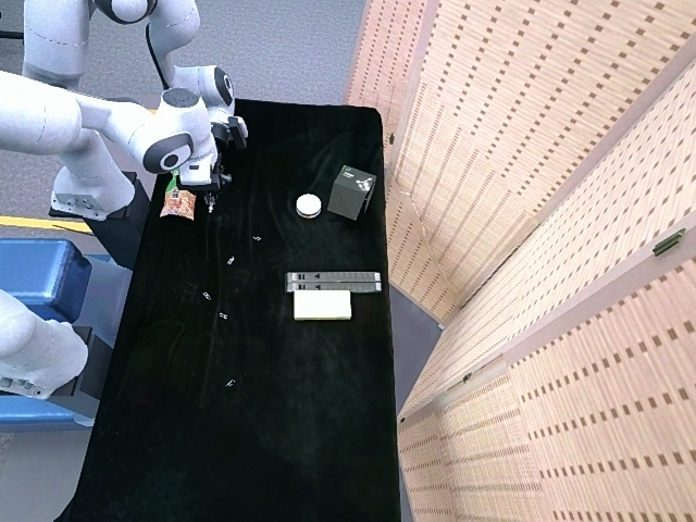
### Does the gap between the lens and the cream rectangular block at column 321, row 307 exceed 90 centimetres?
Yes.

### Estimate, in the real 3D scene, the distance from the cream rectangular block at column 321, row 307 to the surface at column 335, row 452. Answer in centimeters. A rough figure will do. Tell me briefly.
Close to 36 centimetres.

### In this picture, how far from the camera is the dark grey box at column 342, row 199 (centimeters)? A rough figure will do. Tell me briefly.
About 129 centimetres.

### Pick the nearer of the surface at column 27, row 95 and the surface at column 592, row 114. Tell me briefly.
The surface at column 27, row 95, I think.

